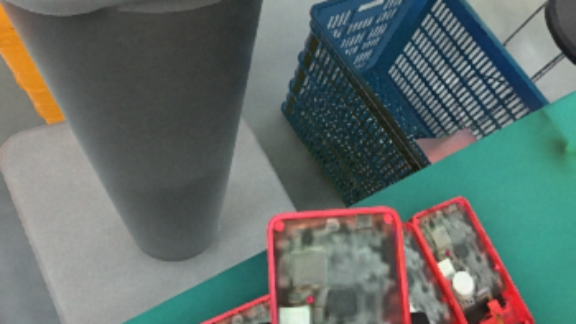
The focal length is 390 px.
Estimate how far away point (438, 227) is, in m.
0.330
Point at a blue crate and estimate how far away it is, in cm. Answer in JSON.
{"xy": [412, 17], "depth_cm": 121.2}
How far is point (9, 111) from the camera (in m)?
1.004
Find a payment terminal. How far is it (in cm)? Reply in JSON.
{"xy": [476, 303], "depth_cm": 31.6}
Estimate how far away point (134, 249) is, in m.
0.729
